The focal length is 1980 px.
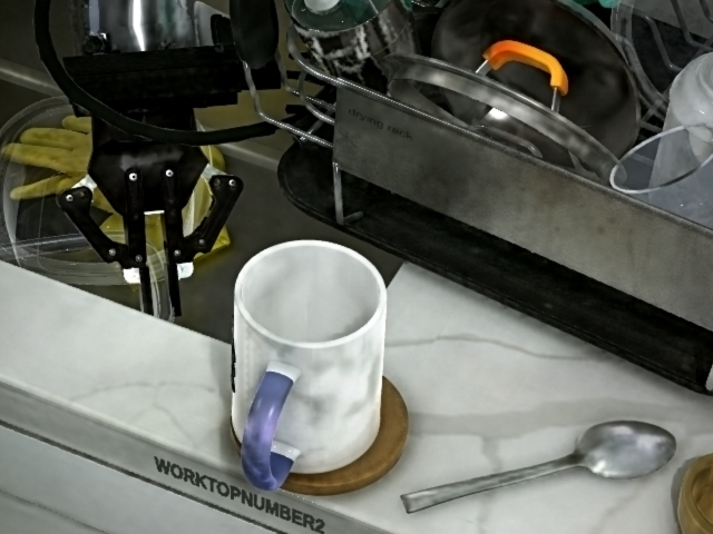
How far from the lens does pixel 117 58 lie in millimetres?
1301

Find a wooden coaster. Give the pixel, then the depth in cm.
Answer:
[362, 476], 105.5 cm

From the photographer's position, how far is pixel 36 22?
1118 mm

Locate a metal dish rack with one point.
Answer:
(711, 297)

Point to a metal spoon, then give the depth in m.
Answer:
(631,438), 1.081 m

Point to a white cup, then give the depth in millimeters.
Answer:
(309, 354), 993 millimeters

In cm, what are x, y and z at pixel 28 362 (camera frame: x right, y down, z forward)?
(-18.6, 5.4, 111.9)

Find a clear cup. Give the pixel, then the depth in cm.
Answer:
(652, 162), 109.5 cm

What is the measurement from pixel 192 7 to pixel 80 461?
1.200 feet

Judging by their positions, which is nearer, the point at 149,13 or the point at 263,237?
the point at 149,13

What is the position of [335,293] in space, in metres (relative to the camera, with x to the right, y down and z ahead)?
(-0.011, 0.014, 1.066)

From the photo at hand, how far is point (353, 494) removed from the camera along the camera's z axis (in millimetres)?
1059

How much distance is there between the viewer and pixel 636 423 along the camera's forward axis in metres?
1.095

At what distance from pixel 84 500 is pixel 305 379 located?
0.753 feet

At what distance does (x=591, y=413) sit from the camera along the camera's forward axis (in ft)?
3.639

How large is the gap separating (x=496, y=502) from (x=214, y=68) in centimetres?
38.5

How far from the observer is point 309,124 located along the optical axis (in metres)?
1.276

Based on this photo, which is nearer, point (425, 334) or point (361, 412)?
point (361, 412)

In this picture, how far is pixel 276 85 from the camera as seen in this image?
130.6 cm

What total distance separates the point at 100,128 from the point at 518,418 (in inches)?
16.23

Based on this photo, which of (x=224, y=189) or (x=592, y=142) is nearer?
(x=592, y=142)

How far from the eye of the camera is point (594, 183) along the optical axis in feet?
3.465
